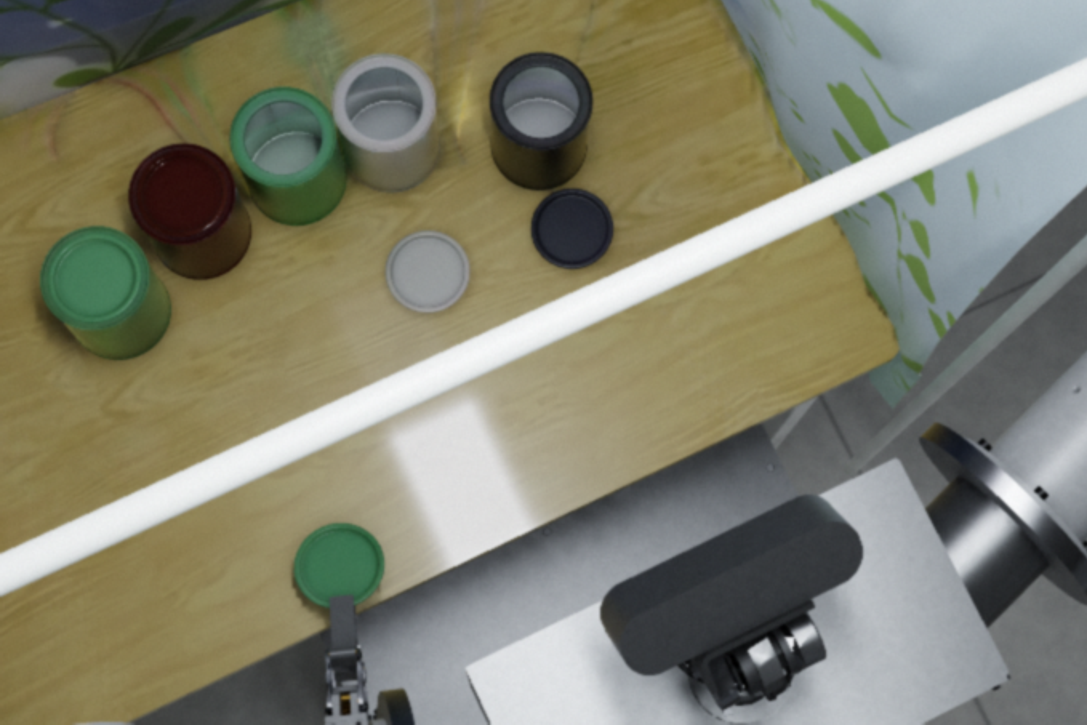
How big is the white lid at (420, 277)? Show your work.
Real size ≈ 8.7 cm
Edge pixels: (398, 300), (457, 241)
Apparent size = √((457 − 398)² + (300 − 241)²) = 83 px
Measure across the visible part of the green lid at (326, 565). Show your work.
Real size ≈ 8.7 cm
Edge pixels: (294, 565), (383, 565)
Apparent size = 383 − 294 = 89 px
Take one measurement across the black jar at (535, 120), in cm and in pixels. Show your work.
Real size ≈ 9.6 cm
Edge pixels: (491, 120), (588, 120)
Apparent size = 588 − 491 = 97 px
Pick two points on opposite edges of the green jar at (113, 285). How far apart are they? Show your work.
Real size ≈ 9.9 cm
Edge pixels: (67, 327), (145, 257)
Apparent size = √((145 − 67)² + (327 − 257)²) = 105 px
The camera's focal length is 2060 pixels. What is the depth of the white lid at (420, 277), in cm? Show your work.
Depth = focal length × real size / apparent size = 2060 × 8.7 / 83 = 215.9 cm
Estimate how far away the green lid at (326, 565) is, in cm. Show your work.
Depth = focal length × real size / apparent size = 2060 × 8.7 / 89 = 201.4 cm
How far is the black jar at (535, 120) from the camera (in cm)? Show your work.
Depth = focal length × real size / apparent size = 2060 × 9.6 / 97 = 203.9 cm
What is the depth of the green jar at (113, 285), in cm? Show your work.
Depth = focal length × real size / apparent size = 2060 × 9.9 / 105 = 194.2 cm
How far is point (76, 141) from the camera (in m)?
2.151
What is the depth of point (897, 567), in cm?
136.4
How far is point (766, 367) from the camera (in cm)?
213.1
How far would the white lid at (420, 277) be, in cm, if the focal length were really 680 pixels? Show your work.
Depth = focal length × real size / apparent size = 680 × 8.7 / 83 = 71.3 cm
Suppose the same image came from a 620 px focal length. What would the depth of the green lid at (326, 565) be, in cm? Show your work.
Depth = focal length × real size / apparent size = 620 × 8.7 / 89 = 60.6 cm
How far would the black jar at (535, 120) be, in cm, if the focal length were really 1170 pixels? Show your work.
Depth = focal length × real size / apparent size = 1170 × 9.6 / 97 = 115.8 cm
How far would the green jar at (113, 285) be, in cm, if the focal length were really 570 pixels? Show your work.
Depth = focal length × real size / apparent size = 570 × 9.9 / 105 = 53.7 cm
